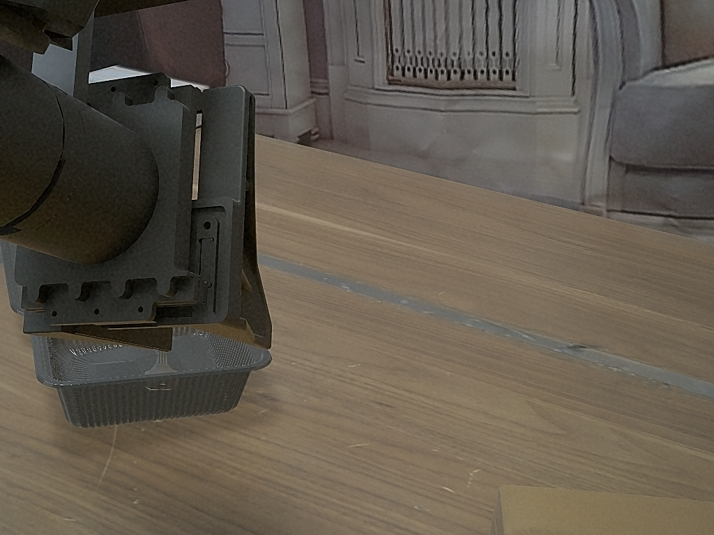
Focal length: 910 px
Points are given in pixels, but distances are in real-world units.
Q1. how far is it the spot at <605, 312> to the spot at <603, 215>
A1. Approximately 208 mm.

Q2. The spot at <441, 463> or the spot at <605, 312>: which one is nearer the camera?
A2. The spot at <441, 463>.

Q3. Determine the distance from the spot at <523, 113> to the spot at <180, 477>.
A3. Approximately 554 mm.

